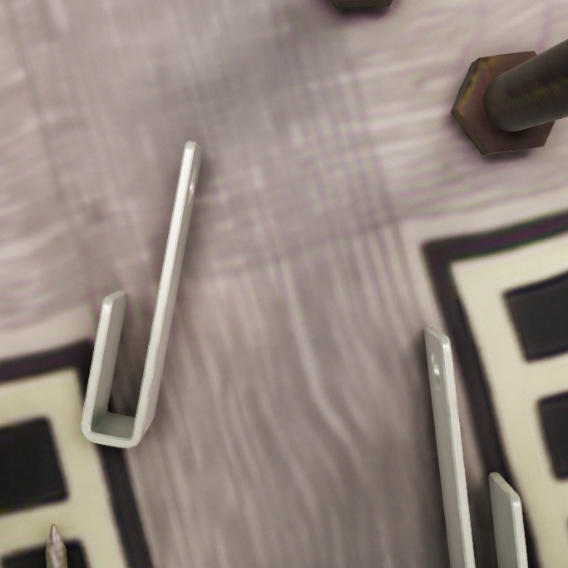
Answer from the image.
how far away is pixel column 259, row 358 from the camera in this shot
13.4 centimeters
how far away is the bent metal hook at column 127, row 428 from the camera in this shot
12.6 centimeters
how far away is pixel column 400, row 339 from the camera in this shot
13.4 centimeters
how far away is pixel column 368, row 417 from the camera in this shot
13.5 centimeters
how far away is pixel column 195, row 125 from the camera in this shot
13.1 centimeters
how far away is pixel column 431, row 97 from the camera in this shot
13.1 centimeters
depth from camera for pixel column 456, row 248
13.3 centimeters
